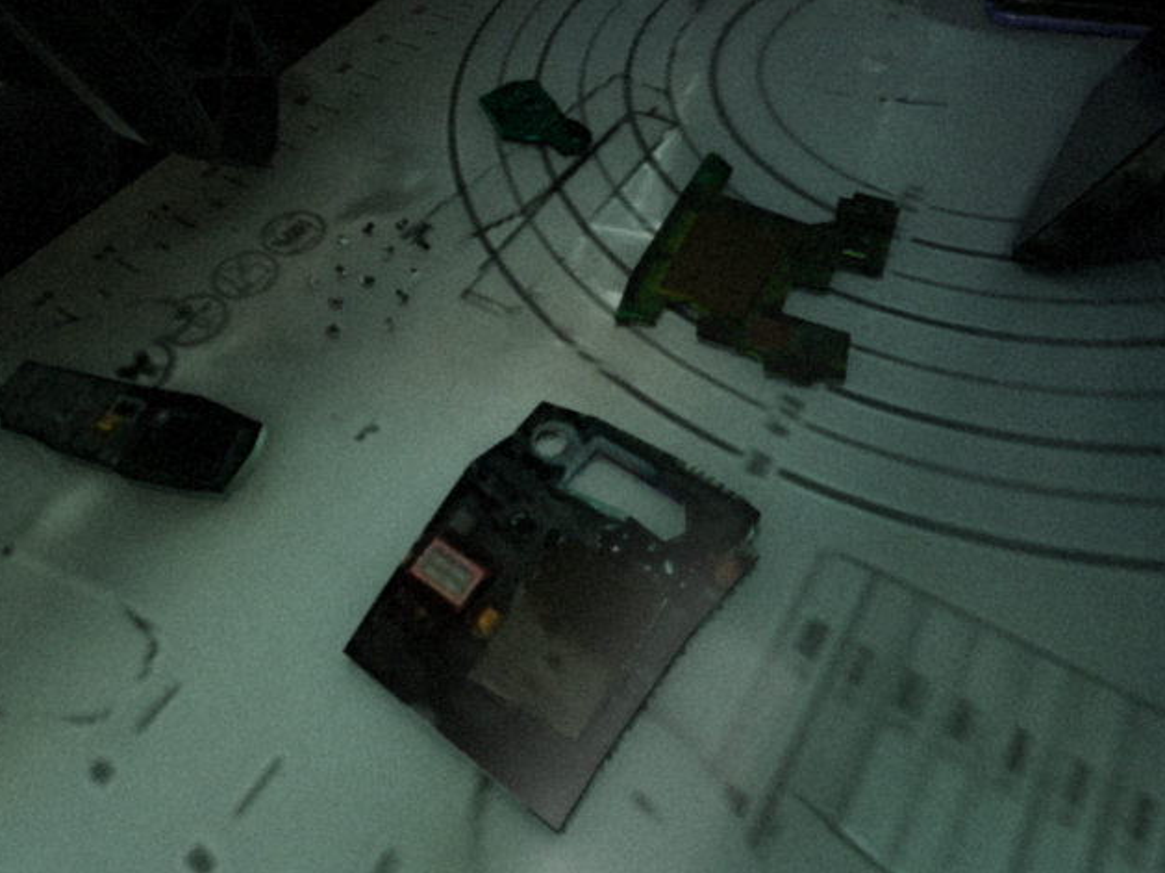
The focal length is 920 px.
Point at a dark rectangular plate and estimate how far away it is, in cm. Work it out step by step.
Position in the image: (497, 640)
Opposite edges: (446, 741), (659, 448)
Apparent size = sqrt((659 - 446)**2 + (741 - 448)**2) = 362 px
Physical size ~ 6.8 cm
Distance = focal length * physical size / apparent size = 920 * 6.8 / 362 = 17.3 cm
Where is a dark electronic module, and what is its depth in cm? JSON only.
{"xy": [156, 425], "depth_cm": 20.1}
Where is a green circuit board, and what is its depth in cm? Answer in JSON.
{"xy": [541, 123], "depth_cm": 26.4}
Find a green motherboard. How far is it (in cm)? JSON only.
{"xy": [734, 247], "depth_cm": 22.1}
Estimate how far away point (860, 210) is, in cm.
22.4
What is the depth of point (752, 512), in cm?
17.5
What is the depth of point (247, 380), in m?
0.213
